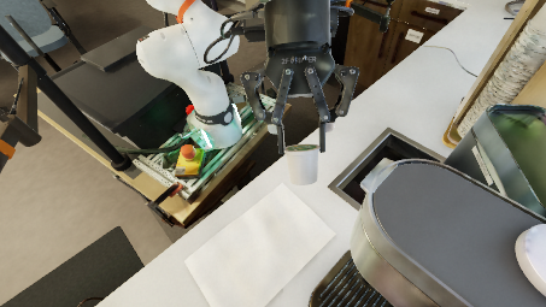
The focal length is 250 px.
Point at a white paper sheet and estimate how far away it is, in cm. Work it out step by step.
Location: (260, 265)
Opposite edges: (207, 300), (304, 203)
Size in pixels = sqrt((304 - 207)**2 + (300 - 203)**2) = 137 px
True size ~ 28.2 cm
Distance = focal length * true size / size in pixels = 250 * 28.2 / 137 = 51.5 cm
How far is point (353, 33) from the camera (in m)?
1.926
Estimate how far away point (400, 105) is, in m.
0.803
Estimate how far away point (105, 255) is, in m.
1.409
